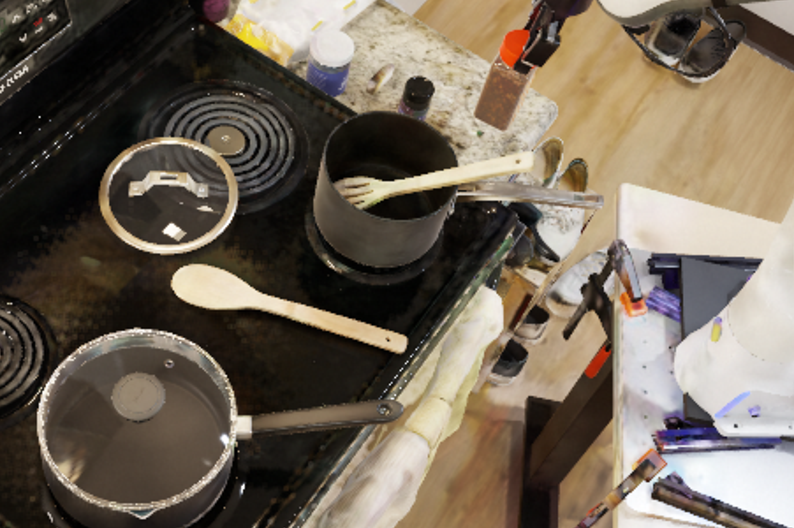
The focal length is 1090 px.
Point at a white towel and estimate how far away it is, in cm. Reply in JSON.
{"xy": [352, 518], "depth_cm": 130.6}
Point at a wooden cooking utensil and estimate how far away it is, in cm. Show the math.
Location: (227, 293)
Endpoints: (172, 278), (406, 336)
Apparent span = √((406 − 172)² + (336 − 278)²) = 241 px
Real span ≈ 30.2 cm
Distance = focal length × real span ÷ apparent span = 1090 × 30.2 ÷ 241 = 136.6 cm
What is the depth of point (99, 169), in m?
1.445
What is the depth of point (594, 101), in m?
2.946
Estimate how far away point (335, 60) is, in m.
1.587
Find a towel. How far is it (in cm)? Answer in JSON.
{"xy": [441, 405], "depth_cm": 140.4}
